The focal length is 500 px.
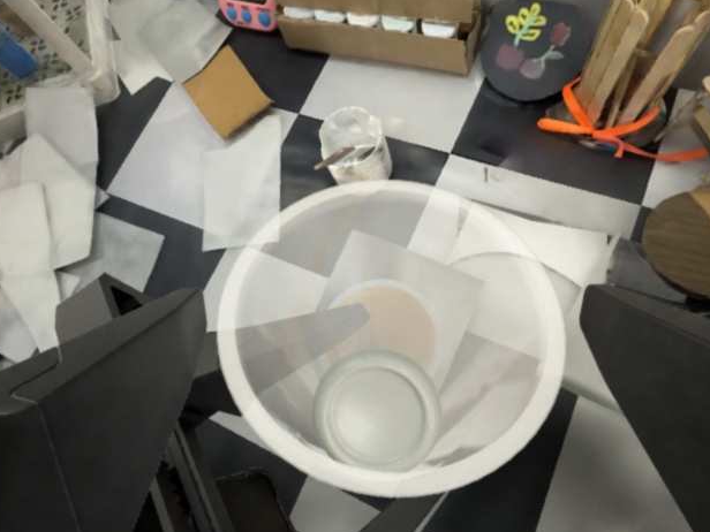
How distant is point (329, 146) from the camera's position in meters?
0.383

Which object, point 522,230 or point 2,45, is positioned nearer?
point 522,230

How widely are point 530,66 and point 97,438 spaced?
1.306 feet

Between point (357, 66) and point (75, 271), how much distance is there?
309mm

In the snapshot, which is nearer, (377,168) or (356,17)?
(377,168)

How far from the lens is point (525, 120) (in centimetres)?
39.0

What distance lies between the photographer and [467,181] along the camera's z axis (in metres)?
0.384

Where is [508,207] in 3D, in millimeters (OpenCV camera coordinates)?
(115, -44, 370)

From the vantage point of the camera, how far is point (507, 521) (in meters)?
0.305

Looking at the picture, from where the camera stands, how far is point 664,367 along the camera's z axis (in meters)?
0.086

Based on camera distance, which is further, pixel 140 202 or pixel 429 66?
pixel 140 202

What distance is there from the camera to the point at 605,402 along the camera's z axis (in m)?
0.314

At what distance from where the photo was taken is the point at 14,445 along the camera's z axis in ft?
0.185

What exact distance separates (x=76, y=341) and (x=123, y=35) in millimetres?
544

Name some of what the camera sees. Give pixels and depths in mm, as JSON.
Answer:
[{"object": "translucent plastic container", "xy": [403, 328], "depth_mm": 175}, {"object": "wooden stick brush holder", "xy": [606, 53], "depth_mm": 311}]

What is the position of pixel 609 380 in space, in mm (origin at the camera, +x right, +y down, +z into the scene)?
(51, 23, 101)

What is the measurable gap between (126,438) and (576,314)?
0.314 m

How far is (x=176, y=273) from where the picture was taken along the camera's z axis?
411 mm
